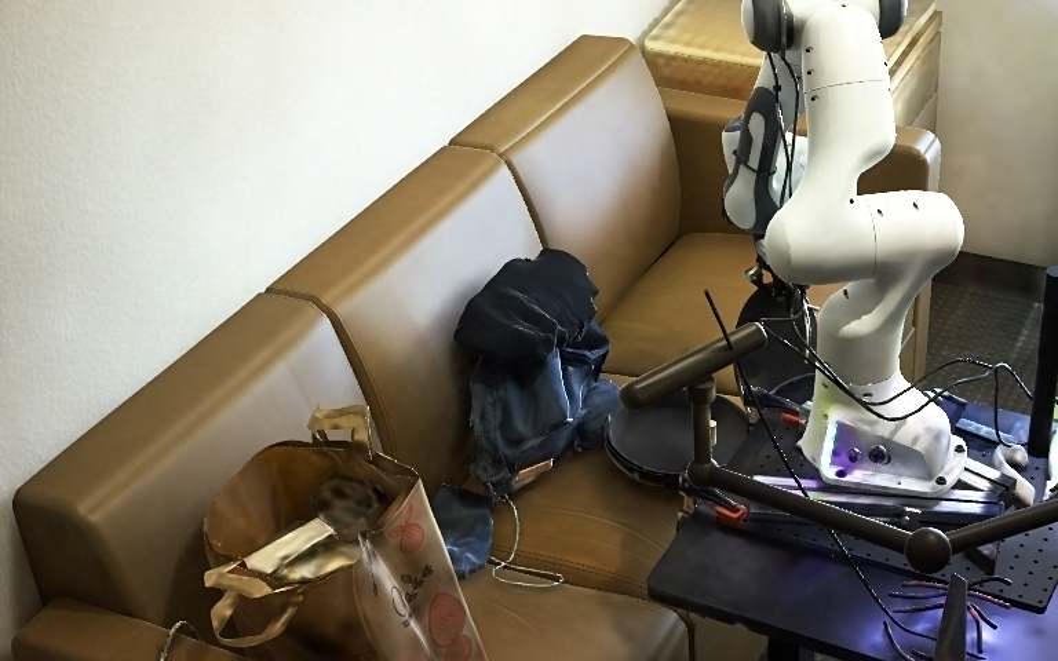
Query: Tell me how wide the dark navy clothing at column 536, row 294 is.
Result: My estimate is 0.18 m.
